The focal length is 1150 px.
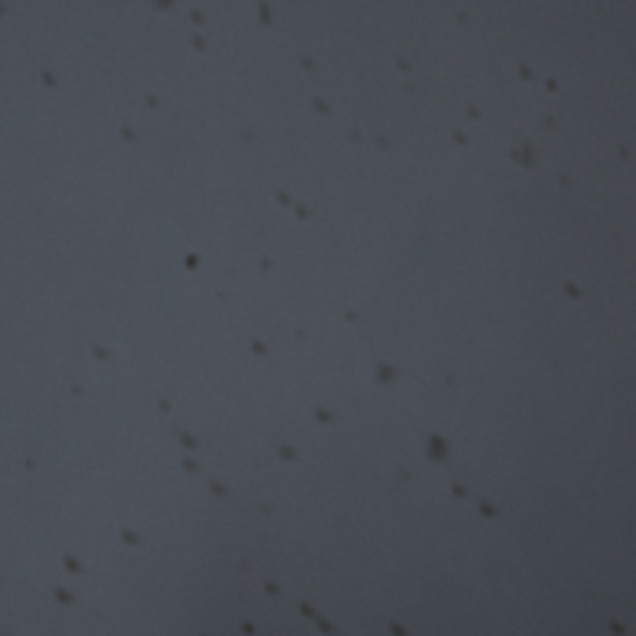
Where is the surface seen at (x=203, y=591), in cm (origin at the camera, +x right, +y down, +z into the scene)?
(-2.1, 4.9, 20.5)

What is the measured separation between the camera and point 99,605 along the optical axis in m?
0.203

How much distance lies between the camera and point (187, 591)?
20.5 centimetres

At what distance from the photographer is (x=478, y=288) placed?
0.757 feet

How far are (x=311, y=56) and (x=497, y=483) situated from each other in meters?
0.099

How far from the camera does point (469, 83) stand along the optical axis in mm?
248

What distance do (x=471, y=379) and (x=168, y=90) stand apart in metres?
0.088

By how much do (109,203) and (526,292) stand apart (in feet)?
0.281

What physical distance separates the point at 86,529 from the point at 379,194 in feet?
0.294

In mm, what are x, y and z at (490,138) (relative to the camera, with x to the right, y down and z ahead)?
(36, -37, 243)

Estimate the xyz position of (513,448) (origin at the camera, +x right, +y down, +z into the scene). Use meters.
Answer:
(0.036, 0.025, 0.219)

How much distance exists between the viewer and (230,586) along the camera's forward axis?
8.10 inches

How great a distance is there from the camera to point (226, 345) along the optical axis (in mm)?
222

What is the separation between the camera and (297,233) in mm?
232

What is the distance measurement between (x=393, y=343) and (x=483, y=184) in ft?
0.131

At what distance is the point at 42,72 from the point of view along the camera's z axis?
9.49 inches

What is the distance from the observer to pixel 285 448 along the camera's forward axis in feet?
0.708
